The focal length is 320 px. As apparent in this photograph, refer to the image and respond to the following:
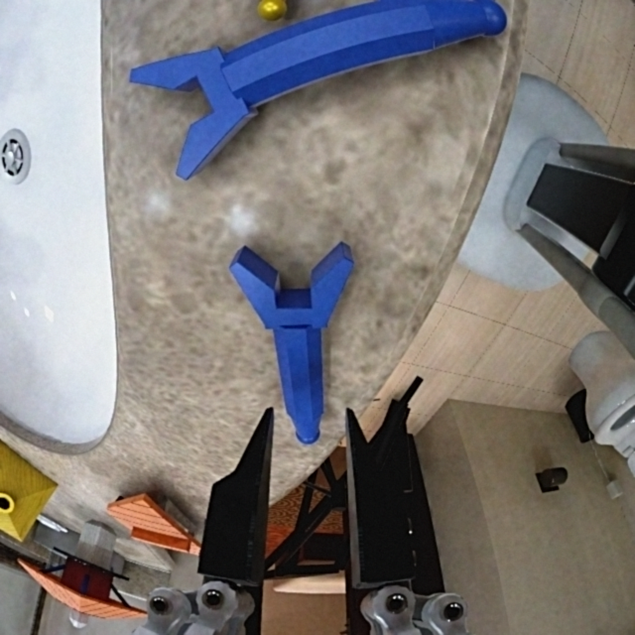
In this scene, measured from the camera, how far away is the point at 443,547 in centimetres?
103.5

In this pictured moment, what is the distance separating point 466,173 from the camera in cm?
8.3

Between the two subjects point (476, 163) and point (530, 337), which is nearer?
point (476, 163)

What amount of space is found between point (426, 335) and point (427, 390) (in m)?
0.332

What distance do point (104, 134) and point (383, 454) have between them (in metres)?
1.413

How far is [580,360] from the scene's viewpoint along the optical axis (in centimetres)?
116.9

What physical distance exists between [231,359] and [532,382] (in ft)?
5.614

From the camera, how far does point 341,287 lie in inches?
3.59

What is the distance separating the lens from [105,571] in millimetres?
291

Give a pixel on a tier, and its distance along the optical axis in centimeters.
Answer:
[76,582], 25.3 centimeters

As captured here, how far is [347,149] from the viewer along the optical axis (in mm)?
81

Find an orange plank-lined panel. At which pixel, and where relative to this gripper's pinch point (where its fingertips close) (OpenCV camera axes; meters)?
(148, 525), offset (-0.156, 0.162, 0.113)

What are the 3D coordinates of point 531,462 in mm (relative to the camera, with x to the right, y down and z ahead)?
(1029, 700, 1166)

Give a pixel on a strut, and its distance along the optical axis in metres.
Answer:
(290, 330), 0.098 metres

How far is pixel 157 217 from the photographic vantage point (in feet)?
0.300

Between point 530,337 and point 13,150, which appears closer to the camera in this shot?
point 13,150

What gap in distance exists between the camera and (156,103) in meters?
0.070

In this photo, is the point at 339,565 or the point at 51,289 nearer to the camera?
the point at 51,289

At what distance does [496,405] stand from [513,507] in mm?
606

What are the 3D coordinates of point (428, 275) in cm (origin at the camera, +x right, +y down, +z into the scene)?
(3.9, -1.5, 10.5)
